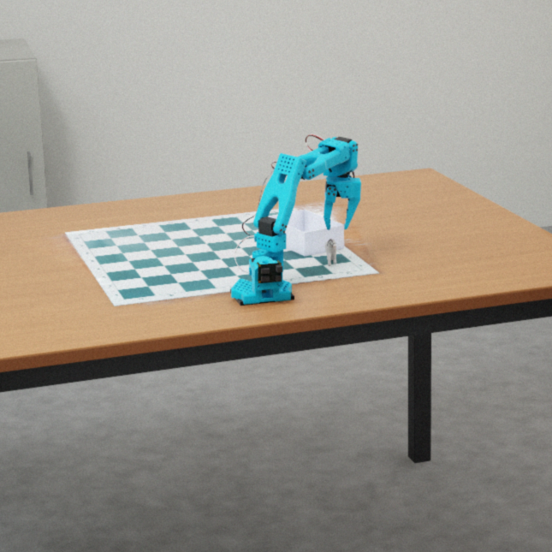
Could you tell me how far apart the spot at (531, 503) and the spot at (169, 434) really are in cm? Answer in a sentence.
As the crow flies, the spot at (531, 503) to the spot at (169, 434) is 99 cm.
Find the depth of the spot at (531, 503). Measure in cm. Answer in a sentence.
The spot at (531, 503) has a depth from the camera of 350 cm.
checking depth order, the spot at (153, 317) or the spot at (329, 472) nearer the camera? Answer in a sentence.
Of the spot at (153, 317) and the spot at (329, 472), the shallower in depth is the spot at (153, 317).
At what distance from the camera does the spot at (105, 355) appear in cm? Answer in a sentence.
The spot at (105, 355) appears at a camera distance of 248 cm.
